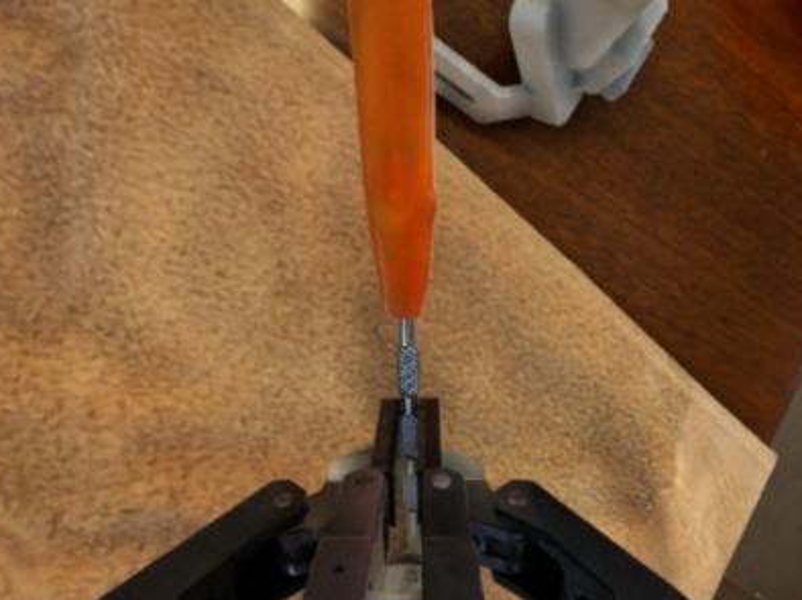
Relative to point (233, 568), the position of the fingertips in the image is higher.
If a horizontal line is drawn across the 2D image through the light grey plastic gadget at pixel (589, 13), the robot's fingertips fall below it.
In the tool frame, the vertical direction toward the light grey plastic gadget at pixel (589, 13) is up.
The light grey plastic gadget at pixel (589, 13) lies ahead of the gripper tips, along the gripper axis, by 6.3 centimetres.
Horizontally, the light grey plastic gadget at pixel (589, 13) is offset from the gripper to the right.
